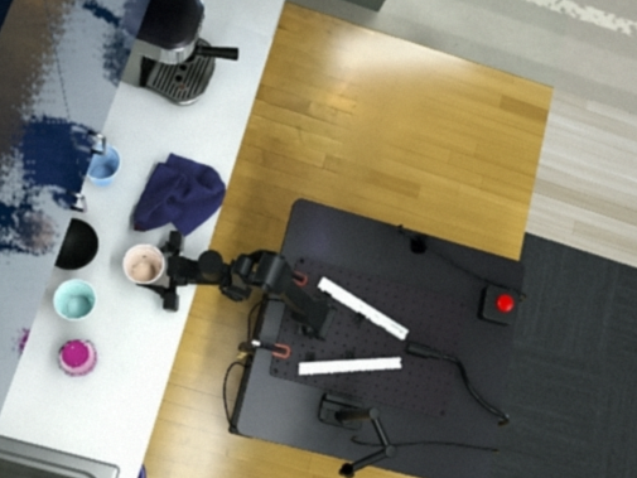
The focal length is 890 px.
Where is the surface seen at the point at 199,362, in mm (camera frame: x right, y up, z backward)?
(-392, -409, -2989)

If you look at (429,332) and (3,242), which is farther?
(429,332)

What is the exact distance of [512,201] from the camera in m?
3.337

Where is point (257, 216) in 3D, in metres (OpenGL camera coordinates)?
(-0.211, 0.080, -3.131)

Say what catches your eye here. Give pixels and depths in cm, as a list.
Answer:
- dark blue cloth (187, 186): 218.5 cm
- drip tray grid (188, 63): 224.4 cm

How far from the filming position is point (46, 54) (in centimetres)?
99.4

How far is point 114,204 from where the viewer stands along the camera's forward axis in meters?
2.181

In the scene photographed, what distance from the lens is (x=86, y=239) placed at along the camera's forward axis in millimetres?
2129

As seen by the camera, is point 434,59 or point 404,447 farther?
point 434,59

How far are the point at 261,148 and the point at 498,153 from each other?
90.6 centimetres

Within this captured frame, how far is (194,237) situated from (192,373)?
90.1 cm

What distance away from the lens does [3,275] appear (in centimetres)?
115.5

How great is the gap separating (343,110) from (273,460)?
1.266 meters

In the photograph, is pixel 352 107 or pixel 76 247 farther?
pixel 352 107

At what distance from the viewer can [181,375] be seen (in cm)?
296.9

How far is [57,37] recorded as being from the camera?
1.026 metres

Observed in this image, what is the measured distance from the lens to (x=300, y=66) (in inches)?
129.13

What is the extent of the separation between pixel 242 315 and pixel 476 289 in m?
0.993
